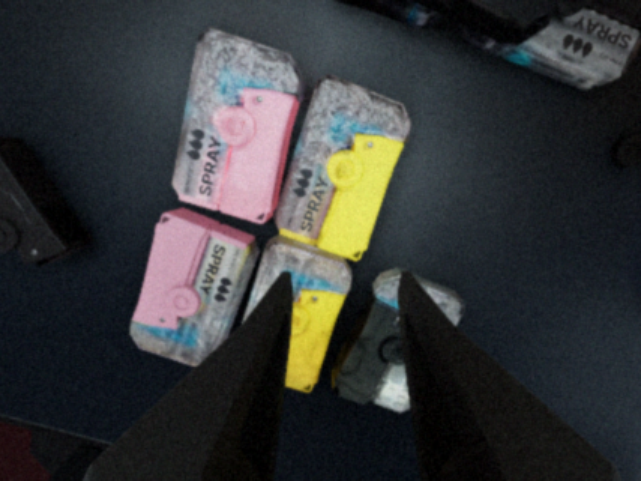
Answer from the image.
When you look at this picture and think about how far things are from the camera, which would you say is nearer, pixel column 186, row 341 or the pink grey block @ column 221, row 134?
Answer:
The pink grey block @ column 221, row 134.
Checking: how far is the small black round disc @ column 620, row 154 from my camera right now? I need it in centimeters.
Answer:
18.5 cm.
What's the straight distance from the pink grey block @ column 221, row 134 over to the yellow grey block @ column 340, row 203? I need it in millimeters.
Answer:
73 mm.
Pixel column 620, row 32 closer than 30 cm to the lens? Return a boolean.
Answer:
True
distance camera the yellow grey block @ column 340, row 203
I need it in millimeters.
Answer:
181 mm.
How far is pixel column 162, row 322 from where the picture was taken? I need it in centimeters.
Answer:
20.2 cm.
